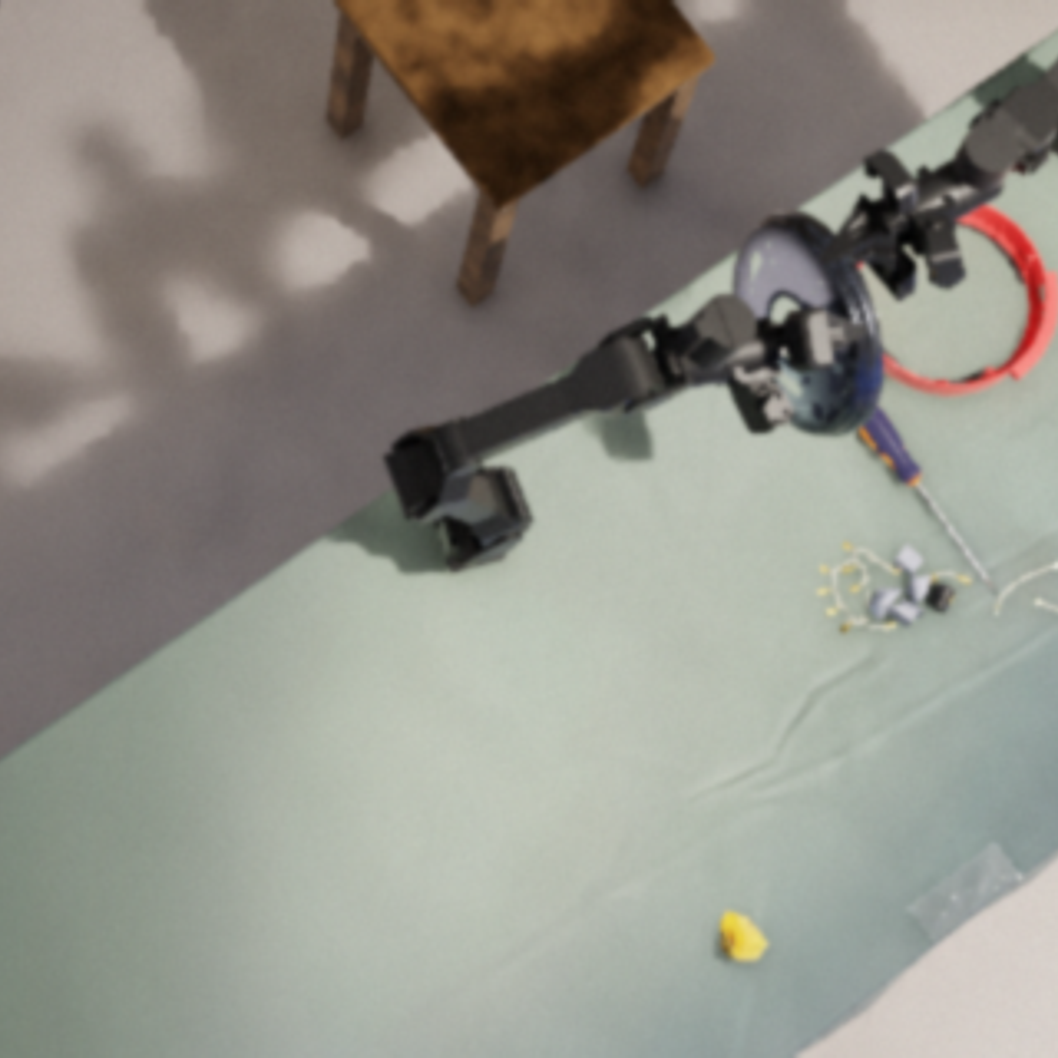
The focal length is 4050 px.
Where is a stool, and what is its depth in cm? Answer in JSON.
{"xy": [481, 104], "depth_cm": 491.4}
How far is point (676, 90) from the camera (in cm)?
497.8
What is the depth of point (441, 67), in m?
4.918
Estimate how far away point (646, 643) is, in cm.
442.8
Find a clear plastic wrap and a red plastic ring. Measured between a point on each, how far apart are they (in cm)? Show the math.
Clear plastic wrap: pixel (957, 904), depth ≈ 439.2 cm
Red plastic ring: pixel (1019, 365), depth ≈ 452.9 cm
Difference in the image plane ≈ 59.6 cm
Depth difference = 452.9 - 439.2 = 13.7 cm
Total distance = sqrt(difference in the image plane^2 + depth difference^2) = sqrt(59.6^2 + 13.7^2) = 61.2 cm
